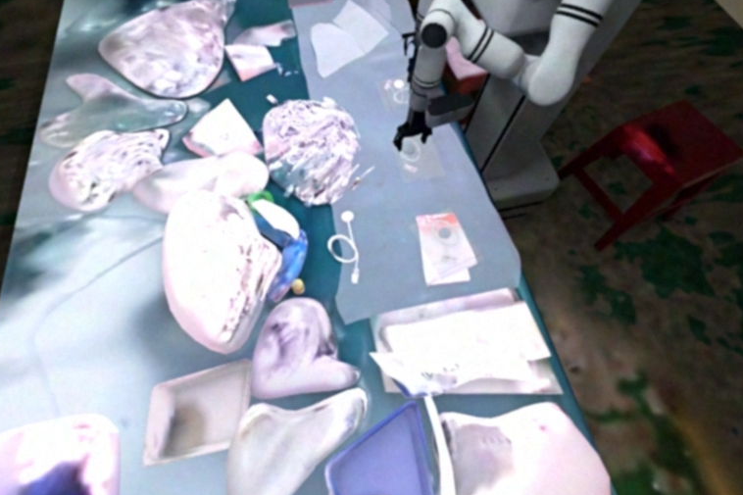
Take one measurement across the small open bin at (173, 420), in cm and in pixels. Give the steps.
Physical size ≈ 14.1 cm
Edges: (187, 375), (207, 453)
Size in pixels = √((207 - 187)² + (453 - 375)²) = 81 px
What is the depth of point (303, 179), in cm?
86.8
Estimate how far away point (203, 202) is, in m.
0.778
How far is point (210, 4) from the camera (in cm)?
118.5
